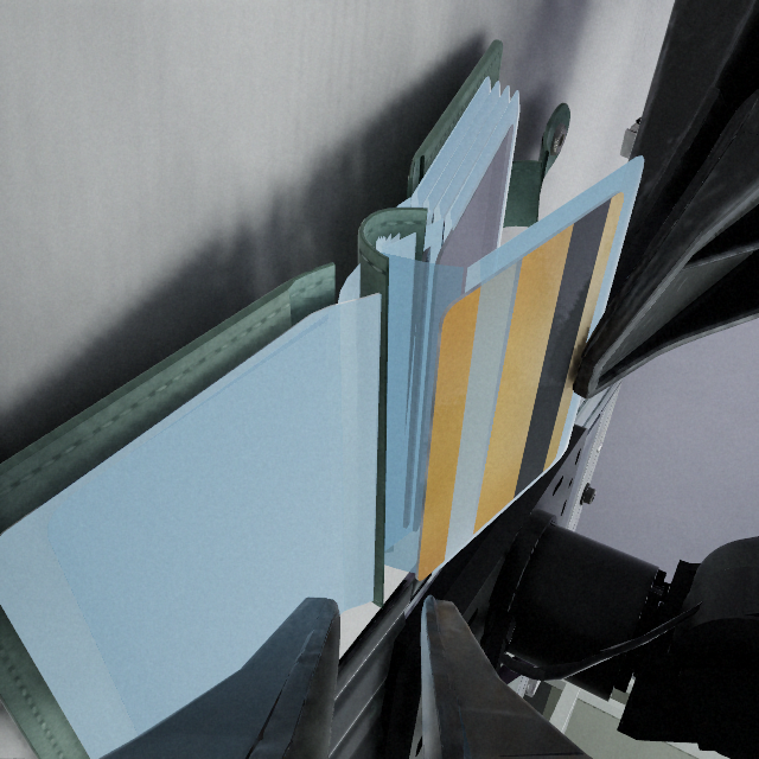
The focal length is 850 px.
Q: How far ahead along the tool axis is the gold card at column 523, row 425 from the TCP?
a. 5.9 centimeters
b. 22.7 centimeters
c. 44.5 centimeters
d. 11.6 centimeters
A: a.
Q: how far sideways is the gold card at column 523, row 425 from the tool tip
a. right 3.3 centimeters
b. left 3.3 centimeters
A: a.
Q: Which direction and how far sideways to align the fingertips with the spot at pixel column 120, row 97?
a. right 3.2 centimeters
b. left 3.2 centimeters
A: b.
